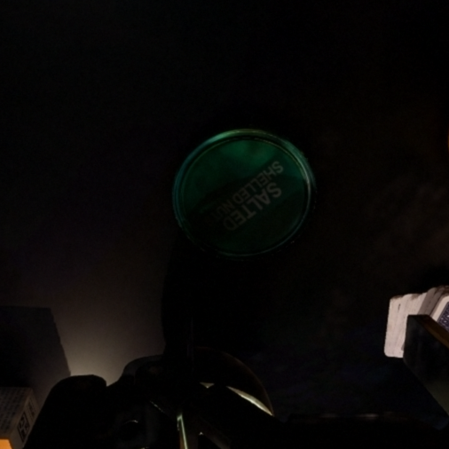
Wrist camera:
> Looking at the picture, what's the actual width of the green round lid in inches? Answer in a sentence.
It's about 3 in across.
> Please report the distance between the lens and the green round lid. [inches] Tell me briefly.
10 in.
